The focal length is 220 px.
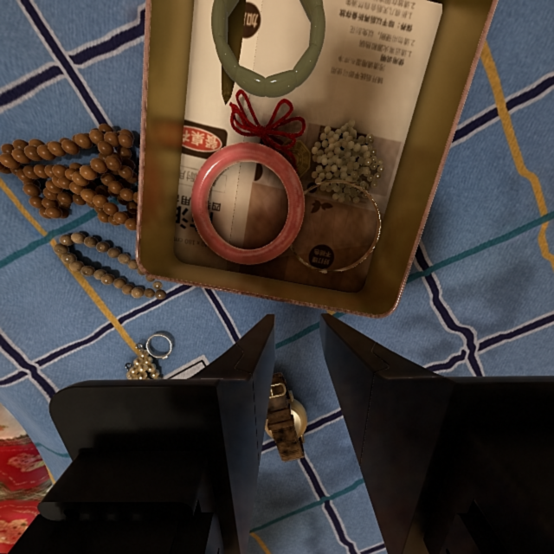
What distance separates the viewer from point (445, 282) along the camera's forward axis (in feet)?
0.557

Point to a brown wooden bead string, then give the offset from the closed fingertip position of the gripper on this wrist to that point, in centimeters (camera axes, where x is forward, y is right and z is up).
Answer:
[83,177], offset (2.1, -12.7, 8.4)

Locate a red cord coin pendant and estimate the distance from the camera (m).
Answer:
(296,154), 0.149 m

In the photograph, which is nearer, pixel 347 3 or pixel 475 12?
pixel 475 12

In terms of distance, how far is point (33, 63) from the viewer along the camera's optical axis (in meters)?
0.135

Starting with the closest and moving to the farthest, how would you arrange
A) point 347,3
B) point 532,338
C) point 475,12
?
point 475,12, point 347,3, point 532,338

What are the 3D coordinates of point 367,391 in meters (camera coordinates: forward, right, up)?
(0.061, 0.025, -0.032)

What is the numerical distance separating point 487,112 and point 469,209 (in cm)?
6.2

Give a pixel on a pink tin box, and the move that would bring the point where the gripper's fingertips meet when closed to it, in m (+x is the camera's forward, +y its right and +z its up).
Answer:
[160,197], offset (0.024, -0.082, 0.072)

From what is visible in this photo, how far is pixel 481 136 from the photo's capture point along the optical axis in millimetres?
149

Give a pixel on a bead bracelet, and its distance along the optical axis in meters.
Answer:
(103, 248), 0.162 meters

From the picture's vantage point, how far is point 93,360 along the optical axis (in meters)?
0.189

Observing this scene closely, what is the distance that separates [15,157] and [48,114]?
4.6cm

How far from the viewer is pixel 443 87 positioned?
120mm

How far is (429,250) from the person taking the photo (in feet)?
0.545

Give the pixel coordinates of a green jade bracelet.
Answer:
[223,50]

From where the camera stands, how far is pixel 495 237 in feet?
0.523

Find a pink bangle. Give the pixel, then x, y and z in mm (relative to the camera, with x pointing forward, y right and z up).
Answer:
[263, 151], at (134, -8, 78)

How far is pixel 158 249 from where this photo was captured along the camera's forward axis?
14.3 cm

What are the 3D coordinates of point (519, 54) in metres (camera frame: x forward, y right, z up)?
(0.136, 0.153, 0.140)

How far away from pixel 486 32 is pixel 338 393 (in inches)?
6.74

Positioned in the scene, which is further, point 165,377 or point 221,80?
point 165,377

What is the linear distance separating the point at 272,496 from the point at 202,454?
0.799 feet
